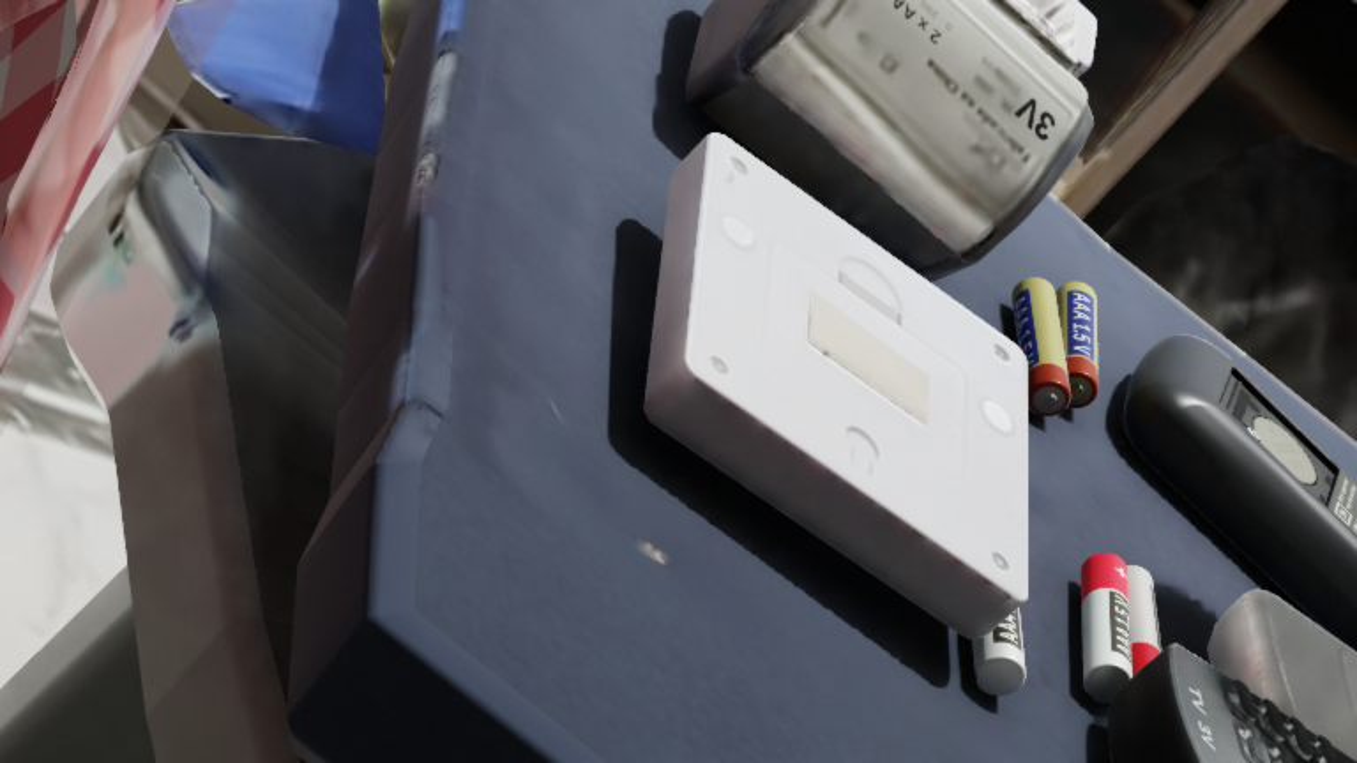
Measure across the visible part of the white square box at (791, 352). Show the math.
Real size ≈ 8.8 cm
Edges: (660, 259), (1028, 521)
Size in the image = sqrt((1028 - 660)^2 + (521 - 259)^2) = 452 px
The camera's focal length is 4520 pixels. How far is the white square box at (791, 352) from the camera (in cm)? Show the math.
Distance = focal length * real size / size in the image = 4520 * 8.8 / 452 = 88.0 cm
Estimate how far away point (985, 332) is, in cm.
92.4
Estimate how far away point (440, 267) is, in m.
0.839
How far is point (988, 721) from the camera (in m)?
0.868
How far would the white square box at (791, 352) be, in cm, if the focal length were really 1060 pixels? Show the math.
Distance = focal length * real size / size in the image = 1060 * 8.8 / 452 = 20.6 cm
